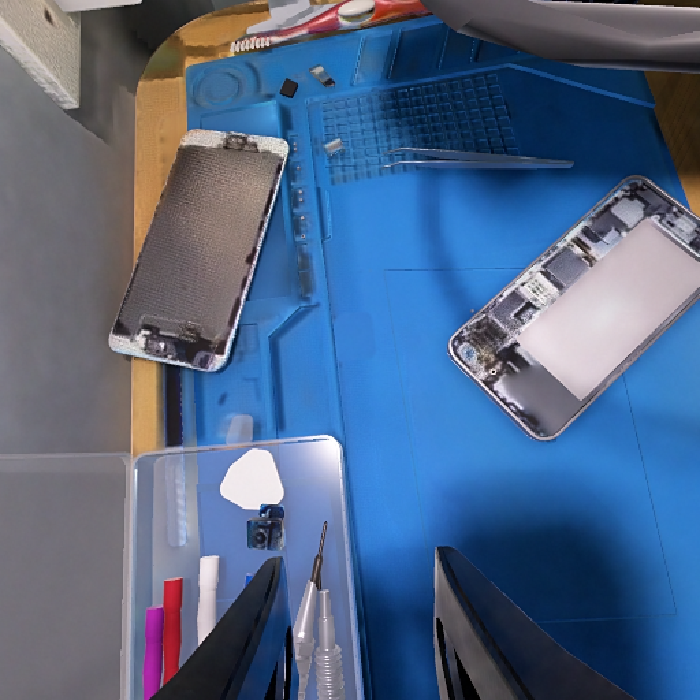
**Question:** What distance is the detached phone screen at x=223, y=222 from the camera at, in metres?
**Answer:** 0.26 m

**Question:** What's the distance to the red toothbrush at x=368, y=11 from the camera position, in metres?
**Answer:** 0.28 m

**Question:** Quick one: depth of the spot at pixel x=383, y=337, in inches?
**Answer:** 10 in

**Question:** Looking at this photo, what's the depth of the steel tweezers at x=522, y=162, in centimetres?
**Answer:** 25 cm

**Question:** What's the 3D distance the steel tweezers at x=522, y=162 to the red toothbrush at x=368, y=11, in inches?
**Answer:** 6 in

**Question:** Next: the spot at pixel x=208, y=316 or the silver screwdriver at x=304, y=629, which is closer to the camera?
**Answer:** the silver screwdriver at x=304, y=629

